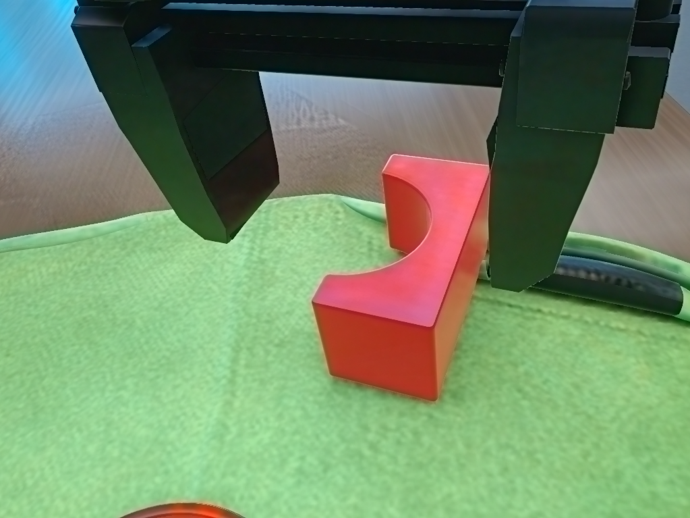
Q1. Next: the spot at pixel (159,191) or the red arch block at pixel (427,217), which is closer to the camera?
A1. The red arch block at pixel (427,217) is nearer the lens.

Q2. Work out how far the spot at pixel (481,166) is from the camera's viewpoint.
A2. Close to 168 mm.

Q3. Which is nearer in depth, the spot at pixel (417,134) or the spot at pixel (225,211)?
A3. The spot at pixel (225,211) is the nearer one.

